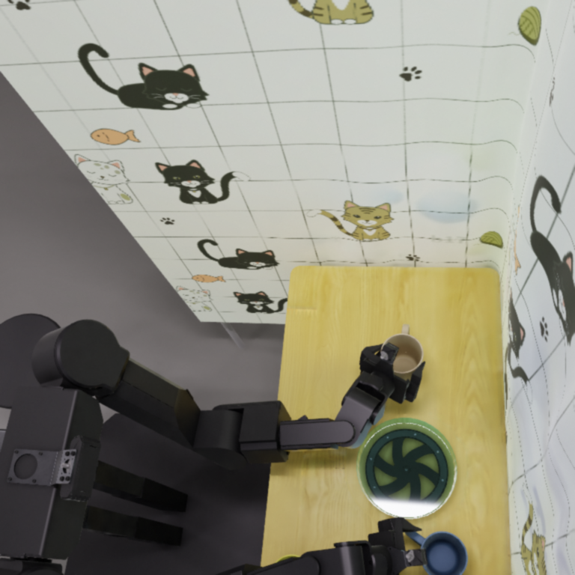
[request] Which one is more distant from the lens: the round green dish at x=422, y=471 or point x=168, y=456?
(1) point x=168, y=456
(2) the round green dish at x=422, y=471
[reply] 1
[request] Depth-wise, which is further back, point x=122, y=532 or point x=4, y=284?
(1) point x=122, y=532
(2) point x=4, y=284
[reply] 2
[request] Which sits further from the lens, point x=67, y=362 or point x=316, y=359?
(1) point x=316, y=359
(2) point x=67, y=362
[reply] 1
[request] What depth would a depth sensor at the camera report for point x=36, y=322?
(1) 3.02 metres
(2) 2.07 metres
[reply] 2
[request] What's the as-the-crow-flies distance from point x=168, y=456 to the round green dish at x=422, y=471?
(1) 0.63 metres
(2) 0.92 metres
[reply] 2
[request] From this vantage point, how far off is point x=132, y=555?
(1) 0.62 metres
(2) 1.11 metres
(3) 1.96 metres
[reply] 3
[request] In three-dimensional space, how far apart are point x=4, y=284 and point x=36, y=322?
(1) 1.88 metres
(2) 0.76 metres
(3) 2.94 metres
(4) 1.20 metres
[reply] 2
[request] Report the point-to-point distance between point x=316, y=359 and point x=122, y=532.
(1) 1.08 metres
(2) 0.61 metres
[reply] 2
